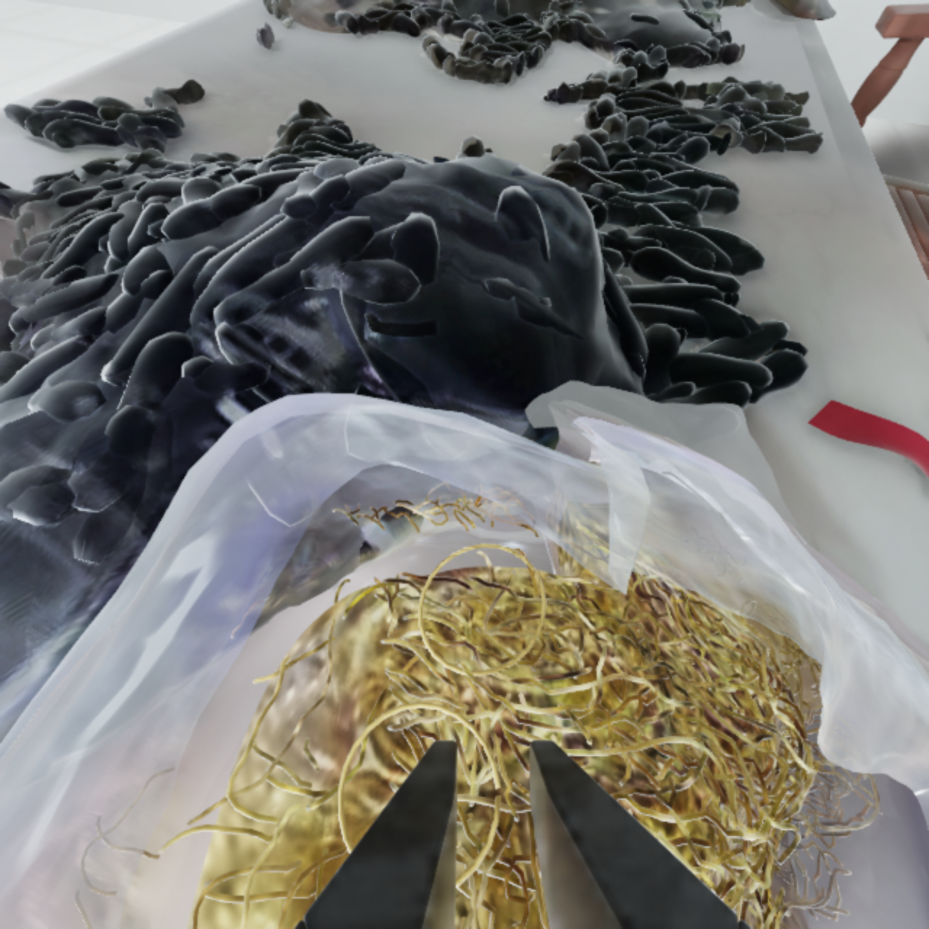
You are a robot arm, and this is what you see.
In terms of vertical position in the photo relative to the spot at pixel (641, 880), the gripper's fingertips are further up.
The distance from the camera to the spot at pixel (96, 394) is 12.2 centimeters.
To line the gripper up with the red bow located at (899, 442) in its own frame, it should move 20.4 centimeters to the right and 7.1 centimeters up.
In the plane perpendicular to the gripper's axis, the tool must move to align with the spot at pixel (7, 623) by 13.2 centimeters to the left and 1.2 centimeters up.
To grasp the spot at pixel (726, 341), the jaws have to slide right.
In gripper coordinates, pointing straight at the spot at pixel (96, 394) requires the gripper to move up.
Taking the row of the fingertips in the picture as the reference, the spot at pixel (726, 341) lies above it.
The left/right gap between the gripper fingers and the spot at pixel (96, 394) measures 12.8 centimeters to the left.
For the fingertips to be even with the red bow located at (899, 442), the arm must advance 10.8 centimeters.
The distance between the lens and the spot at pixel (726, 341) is 20.2 centimeters.
